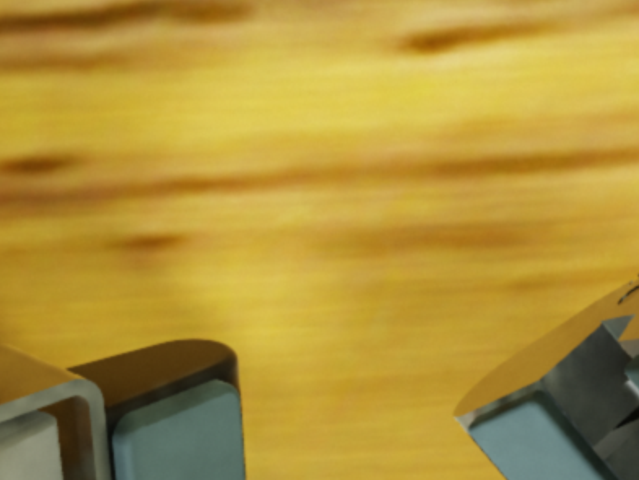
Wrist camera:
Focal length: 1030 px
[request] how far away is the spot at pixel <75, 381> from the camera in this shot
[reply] 0.12 m
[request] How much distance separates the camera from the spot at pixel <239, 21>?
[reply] 0.24 m
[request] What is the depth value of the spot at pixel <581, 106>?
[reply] 0.25 m
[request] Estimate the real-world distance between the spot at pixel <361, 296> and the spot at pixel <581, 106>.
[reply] 0.07 m
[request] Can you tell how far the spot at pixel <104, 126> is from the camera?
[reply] 0.25 m
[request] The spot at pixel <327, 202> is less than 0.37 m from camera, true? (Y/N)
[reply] Y
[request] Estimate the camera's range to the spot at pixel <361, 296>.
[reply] 0.26 m
